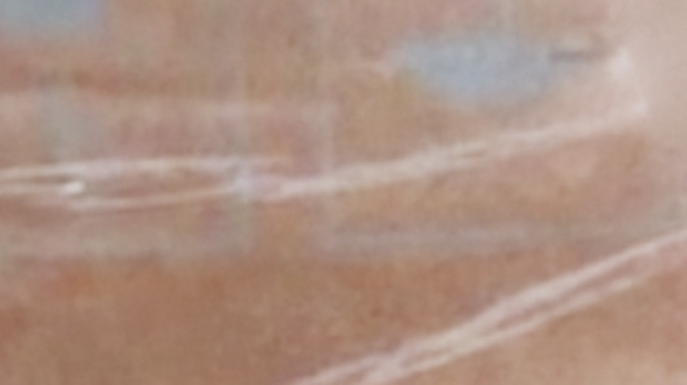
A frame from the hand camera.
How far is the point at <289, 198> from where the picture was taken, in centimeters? 12
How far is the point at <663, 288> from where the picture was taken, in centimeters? 13
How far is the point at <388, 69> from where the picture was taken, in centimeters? 12
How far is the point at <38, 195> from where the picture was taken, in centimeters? 12
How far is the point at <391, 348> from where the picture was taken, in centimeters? 13
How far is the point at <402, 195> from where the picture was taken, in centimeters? 12
